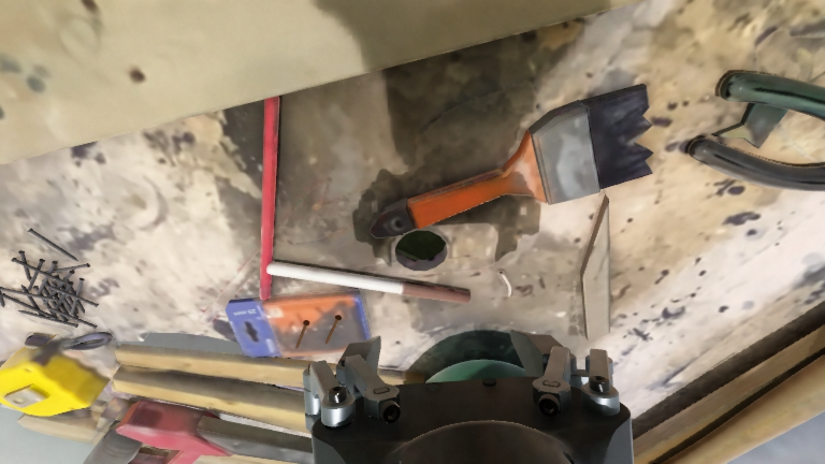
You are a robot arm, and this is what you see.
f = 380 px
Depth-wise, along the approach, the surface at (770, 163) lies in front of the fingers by 1 centimetre.
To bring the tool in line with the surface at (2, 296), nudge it left.
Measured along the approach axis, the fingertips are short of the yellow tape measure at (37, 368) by 7 centimetres.
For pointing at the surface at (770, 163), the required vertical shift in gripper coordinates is up.
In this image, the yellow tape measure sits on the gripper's left.
